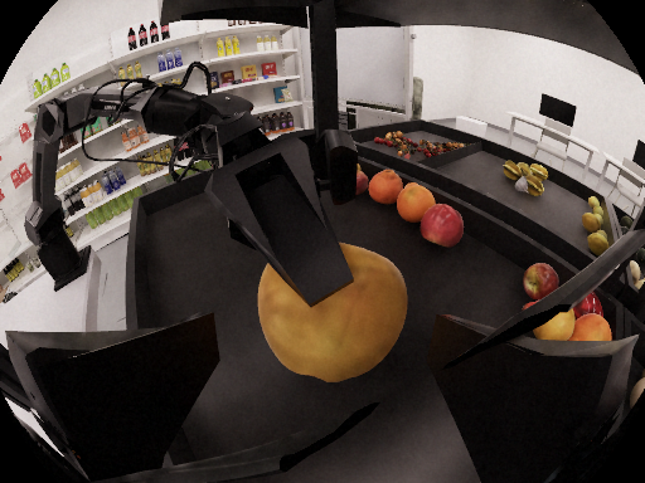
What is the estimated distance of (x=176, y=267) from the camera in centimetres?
50.1

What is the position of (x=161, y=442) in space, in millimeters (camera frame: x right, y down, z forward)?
(-46, 57, 43)

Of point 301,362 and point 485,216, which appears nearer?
point 301,362

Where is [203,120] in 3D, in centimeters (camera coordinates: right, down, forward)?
(-12.2, -12.4, 21.2)

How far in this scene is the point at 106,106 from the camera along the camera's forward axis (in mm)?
179

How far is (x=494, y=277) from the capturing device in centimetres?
43.1

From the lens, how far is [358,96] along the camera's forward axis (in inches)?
60.26

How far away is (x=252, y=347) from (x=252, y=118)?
341 mm

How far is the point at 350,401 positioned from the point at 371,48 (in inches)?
68.88

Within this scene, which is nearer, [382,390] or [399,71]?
[382,390]

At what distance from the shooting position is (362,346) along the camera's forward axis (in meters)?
0.098

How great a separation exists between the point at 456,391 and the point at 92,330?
0.498 metres

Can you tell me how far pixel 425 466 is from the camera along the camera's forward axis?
7.64 inches

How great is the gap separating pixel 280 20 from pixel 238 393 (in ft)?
3.313

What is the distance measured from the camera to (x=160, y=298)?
0.426 m

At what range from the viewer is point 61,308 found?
271 millimetres

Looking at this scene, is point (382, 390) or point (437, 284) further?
point (437, 284)
